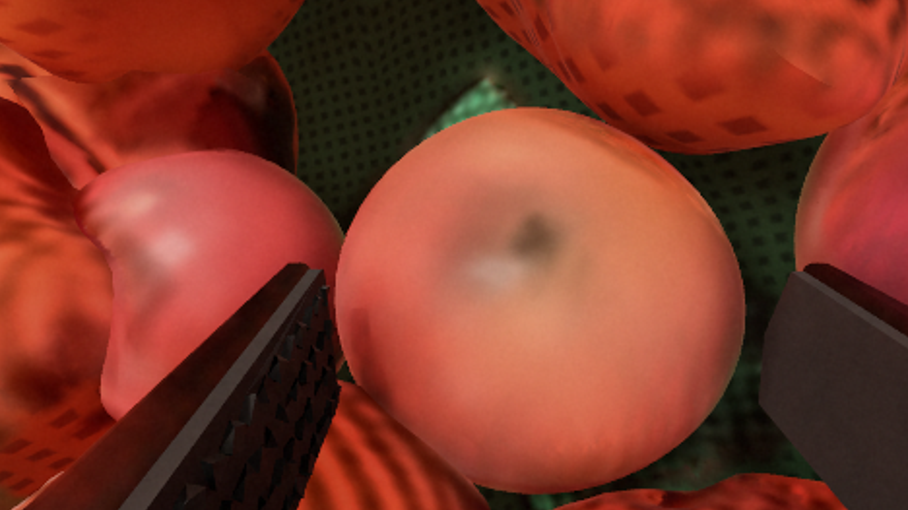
Operator: pointing line of jaws within 0.04 m of the spot at pixel column 235, row 235
a: No
b: Yes
Robot: a
Operator: How far forward of the tool tip is the spot at pixel column 235, row 235, along the tool axis?
a: 0.029 m
b: 0.050 m
Robot: a
Operator: Suppose you drive the end effector forward by 0.03 m. Would you still come up short of the spot at pixel column 68, row 154?
a: No
b: Yes
Robot: b
